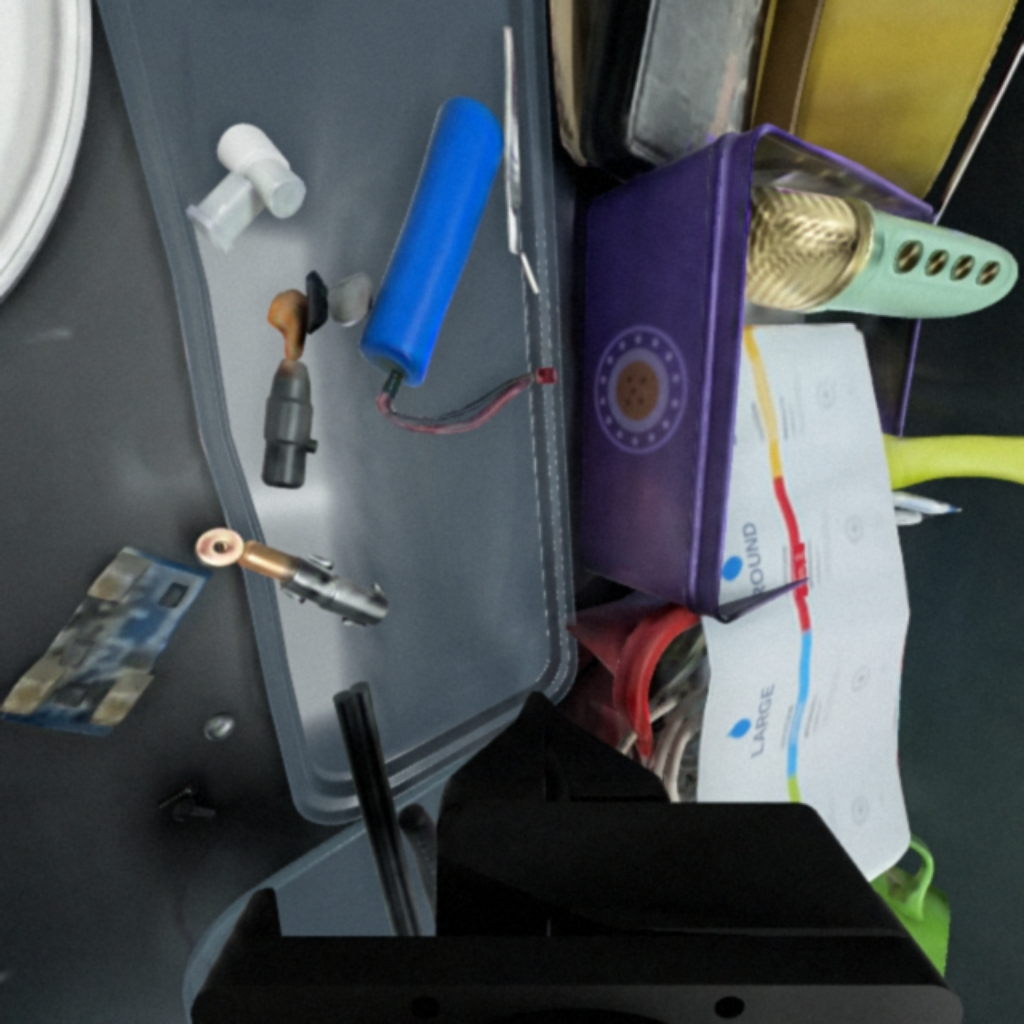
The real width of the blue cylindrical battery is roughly 0.017 metres.
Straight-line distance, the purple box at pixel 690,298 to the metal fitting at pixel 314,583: 0.123 metres.
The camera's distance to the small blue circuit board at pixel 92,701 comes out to 0.103 metres.
